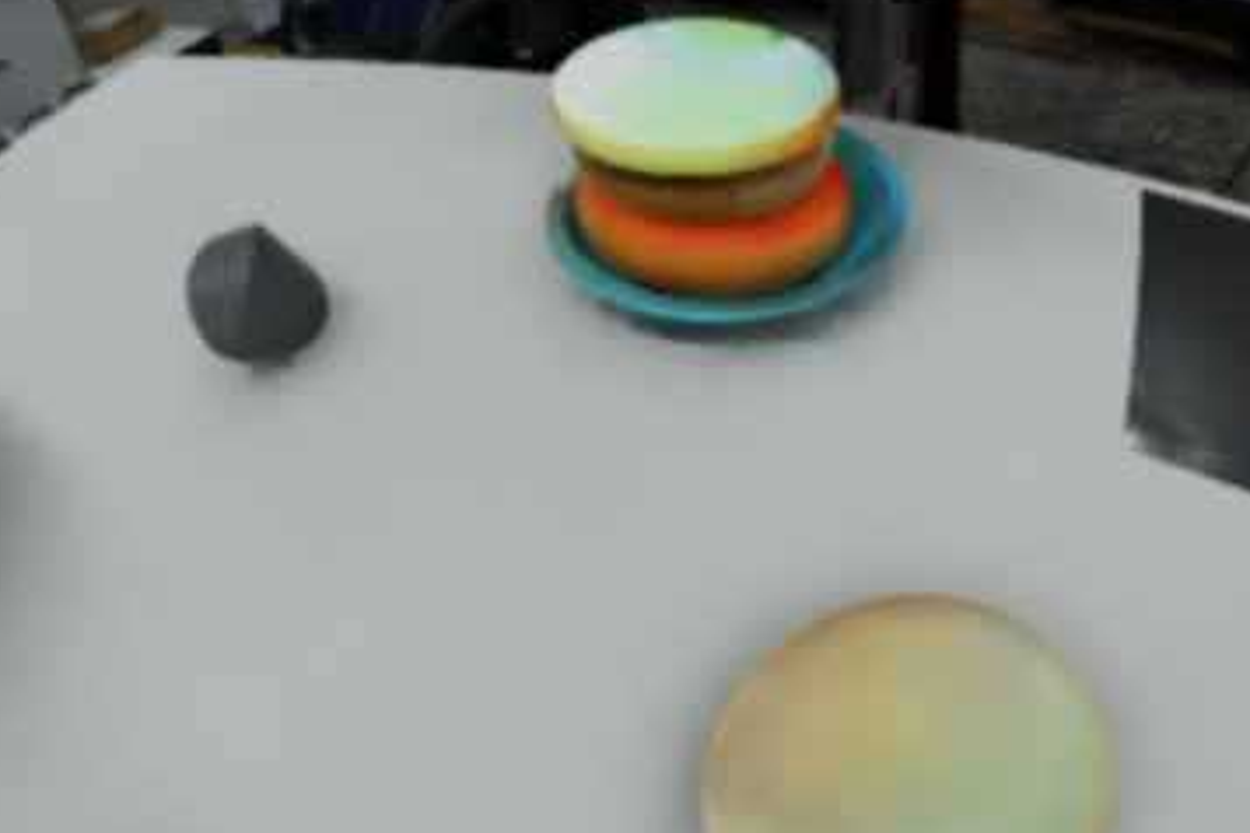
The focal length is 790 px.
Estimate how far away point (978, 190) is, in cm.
20.8
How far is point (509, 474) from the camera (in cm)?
16.6
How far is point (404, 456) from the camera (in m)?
0.176
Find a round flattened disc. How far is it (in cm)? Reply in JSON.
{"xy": [695, 99], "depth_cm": 17.2}
